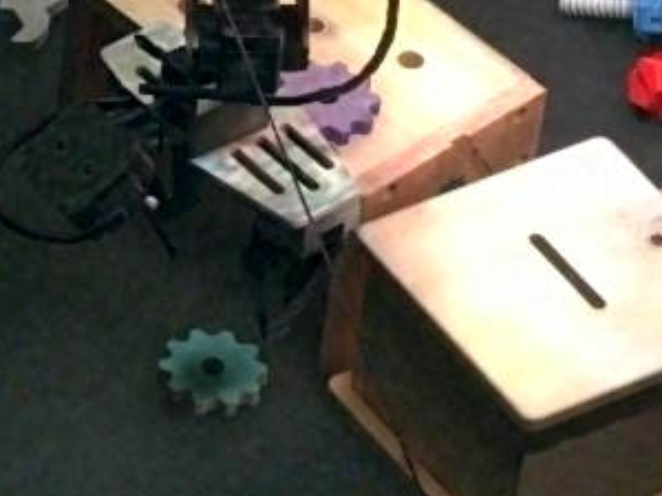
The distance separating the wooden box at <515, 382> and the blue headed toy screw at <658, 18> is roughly 1.3 ft.
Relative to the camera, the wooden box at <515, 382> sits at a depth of 10.2 ft.
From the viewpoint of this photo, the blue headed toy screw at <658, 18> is 11.4 ft away.
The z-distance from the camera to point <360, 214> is 10.4 ft.
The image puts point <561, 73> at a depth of 11.3 ft.
